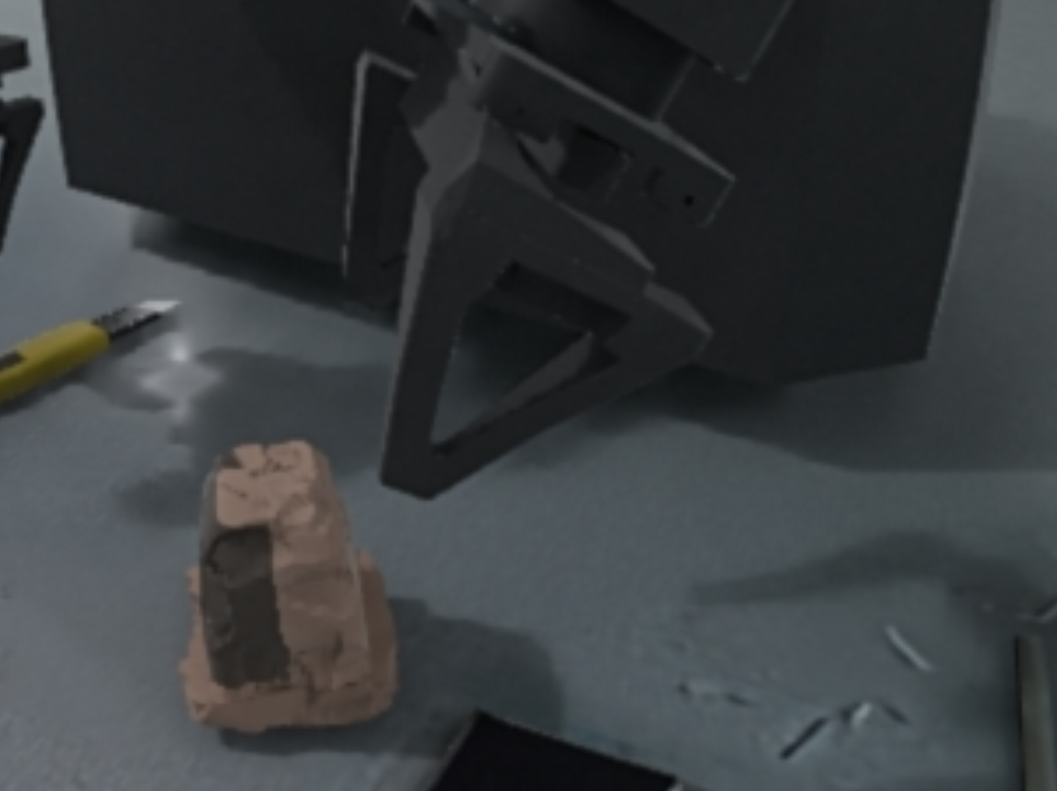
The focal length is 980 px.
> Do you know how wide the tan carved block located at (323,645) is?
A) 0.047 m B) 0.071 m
B) 0.071 m
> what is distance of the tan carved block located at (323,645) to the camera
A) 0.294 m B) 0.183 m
A) 0.294 m
